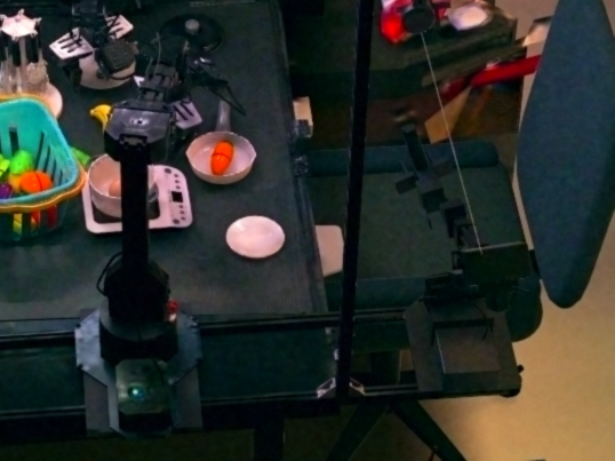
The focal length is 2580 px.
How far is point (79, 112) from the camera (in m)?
4.63
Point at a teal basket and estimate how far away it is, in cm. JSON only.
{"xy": [34, 117], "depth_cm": 447.2}
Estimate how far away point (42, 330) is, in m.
4.25
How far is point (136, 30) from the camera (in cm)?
480.0
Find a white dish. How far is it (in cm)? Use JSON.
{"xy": [247, 232], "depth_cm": 441.7}
